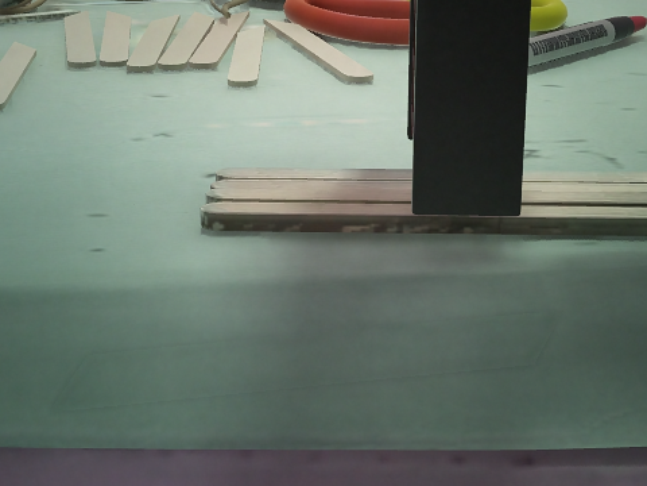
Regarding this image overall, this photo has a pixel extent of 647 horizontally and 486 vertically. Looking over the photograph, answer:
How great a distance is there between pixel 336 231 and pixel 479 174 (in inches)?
1.55

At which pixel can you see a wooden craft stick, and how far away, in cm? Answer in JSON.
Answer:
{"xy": [251, 65], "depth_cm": 56.3}

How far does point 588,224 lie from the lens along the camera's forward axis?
1.245 feet

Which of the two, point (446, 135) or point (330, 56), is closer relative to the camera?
point (446, 135)

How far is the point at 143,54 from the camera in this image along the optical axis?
1.903ft

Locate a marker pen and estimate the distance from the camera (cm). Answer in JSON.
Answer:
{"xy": [582, 34], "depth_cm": 58.5}

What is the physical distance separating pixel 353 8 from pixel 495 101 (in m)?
0.307

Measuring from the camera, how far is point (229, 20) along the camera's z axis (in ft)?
2.121

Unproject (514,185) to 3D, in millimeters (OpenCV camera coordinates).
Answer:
(40, -12, 360)

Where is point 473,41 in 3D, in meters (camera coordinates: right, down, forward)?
(0.031, -0.041, 0.350)

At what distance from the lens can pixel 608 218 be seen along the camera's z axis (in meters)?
0.379

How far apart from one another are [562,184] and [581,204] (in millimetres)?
19

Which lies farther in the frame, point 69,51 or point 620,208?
point 69,51

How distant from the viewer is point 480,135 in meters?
0.357

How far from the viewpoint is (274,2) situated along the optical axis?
688 millimetres

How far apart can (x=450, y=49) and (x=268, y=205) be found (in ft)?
0.205

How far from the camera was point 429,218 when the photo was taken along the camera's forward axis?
0.381 m

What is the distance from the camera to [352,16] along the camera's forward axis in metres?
0.613

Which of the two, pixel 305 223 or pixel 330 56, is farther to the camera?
pixel 330 56
